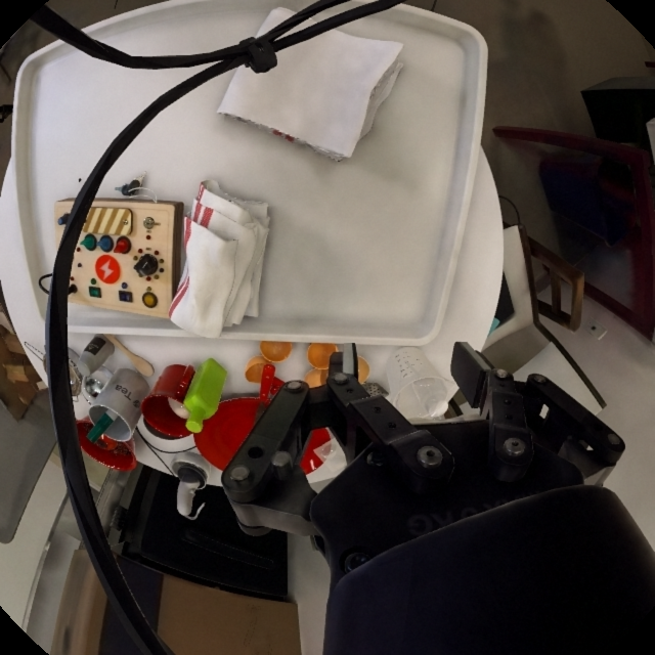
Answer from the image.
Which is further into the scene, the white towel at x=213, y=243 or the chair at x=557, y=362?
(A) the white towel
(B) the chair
(B)
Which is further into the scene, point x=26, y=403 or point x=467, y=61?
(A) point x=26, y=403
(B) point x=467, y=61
(A)
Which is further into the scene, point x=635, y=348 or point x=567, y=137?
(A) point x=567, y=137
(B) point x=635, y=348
(B)
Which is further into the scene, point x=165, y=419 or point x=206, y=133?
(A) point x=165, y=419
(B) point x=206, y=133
(A)
